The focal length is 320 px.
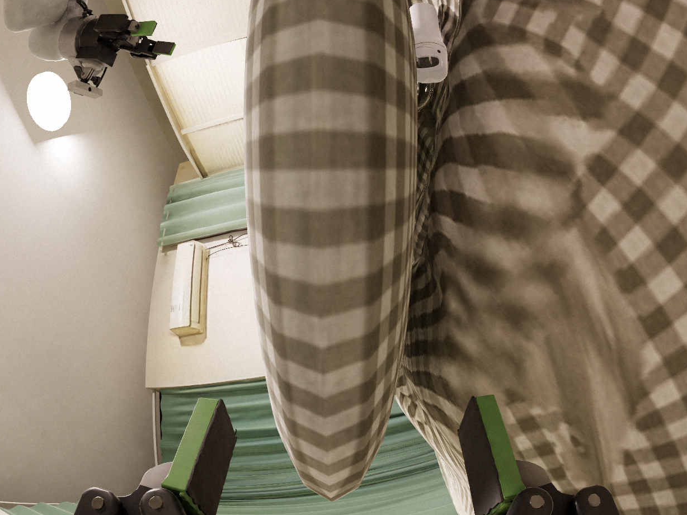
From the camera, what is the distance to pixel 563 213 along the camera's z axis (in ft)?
0.321

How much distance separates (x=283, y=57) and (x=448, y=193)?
0.333 feet

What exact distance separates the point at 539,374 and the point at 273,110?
0.146m

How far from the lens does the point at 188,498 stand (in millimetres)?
61

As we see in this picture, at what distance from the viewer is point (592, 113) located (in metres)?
0.078

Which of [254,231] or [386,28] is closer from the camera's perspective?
[386,28]

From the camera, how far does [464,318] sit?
14.7 centimetres

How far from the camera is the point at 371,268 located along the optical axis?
0.317 ft

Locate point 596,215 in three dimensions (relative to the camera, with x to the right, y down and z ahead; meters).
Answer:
(0.090, -0.015, 0.086)

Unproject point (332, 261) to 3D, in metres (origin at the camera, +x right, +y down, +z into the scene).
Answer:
(-0.003, 0.001, 0.089)

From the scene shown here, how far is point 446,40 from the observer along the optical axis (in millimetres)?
287

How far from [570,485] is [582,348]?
3.24 inches

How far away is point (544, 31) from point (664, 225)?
0.273ft

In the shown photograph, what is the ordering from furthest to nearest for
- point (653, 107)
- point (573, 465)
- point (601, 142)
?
1. point (573, 465)
2. point (601, 142)
3. point (653, 107)

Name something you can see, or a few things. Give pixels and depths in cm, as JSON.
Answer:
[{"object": "pillow", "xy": [343, 370], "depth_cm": 10.2}]

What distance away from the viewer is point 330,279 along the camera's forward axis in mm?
90

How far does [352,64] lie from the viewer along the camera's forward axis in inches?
2.98

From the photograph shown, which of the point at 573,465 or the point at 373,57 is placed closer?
the point at 373,57
